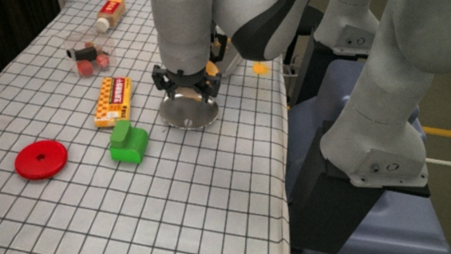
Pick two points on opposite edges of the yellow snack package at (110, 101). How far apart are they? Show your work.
True size ≈ 7.5 cm
Endpoints: (98, 101), (130, 103)
Size in the image = √((130 − 98)² + (103 − 101)²) = 32 px
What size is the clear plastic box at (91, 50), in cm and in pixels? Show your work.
True size ≈ 13.2 cm
Endpoints: (67, 59), (113, 43)
Size in the image = √((113 − 67)² + (59 − 43)²) = 49 px
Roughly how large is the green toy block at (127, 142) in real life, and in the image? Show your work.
True size ≈ 7.2 cm
Endpoints: (125, 161), (130, 126)
Size in the image = √((130 − 125)² + (161 − 126)²) = 35 px
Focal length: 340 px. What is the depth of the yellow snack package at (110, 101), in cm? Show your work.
Distance from the camera = focal length × true size / size in the image = 340 × 7.5 / 32 = 79.7 cm
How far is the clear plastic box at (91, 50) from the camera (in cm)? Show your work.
Distance from the camera = focal length × true size / size in the image = 340 × 13.2 / 49 = 91.6 cm
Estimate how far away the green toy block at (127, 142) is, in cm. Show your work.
Distance from the camera = focal length × true size / size in the image = 340 × 7.2 / 35 = 69.9 cm
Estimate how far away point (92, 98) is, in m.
0.822
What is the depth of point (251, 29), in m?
0.456
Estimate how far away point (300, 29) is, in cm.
167.5
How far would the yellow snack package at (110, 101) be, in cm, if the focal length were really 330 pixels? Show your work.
Distance from the camera = focal length × true size / size in the image = 330 × 7.5 / 32 = 77.3 cm
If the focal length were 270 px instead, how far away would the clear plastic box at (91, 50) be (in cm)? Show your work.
Distance from the camera = focal length × true size / size in the image = 270 × 13.2 / 49 = 72.7 cm
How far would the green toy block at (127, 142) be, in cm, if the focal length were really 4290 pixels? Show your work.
Distance from the camera = focal length × true size / size in the image = 4290 × 7.2 / 35 = 882.5 cm
